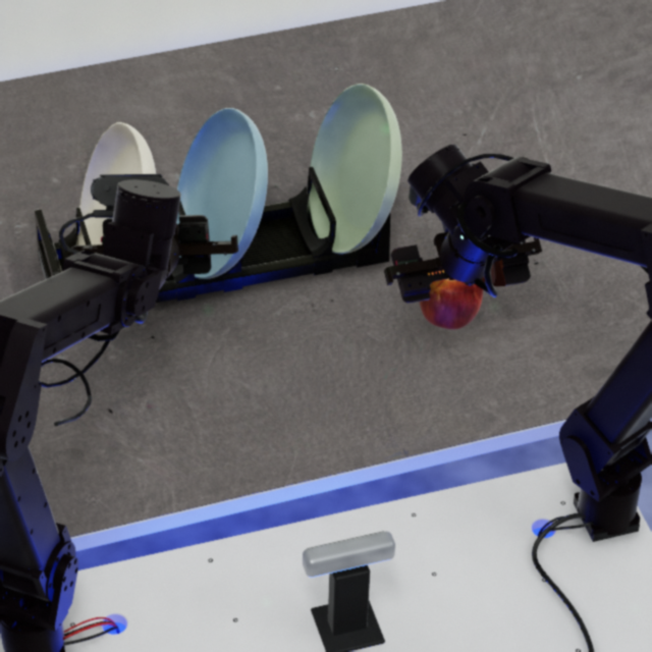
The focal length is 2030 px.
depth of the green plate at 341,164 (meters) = 2.43
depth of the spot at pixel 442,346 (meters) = 2.31
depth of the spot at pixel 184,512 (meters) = 2.13
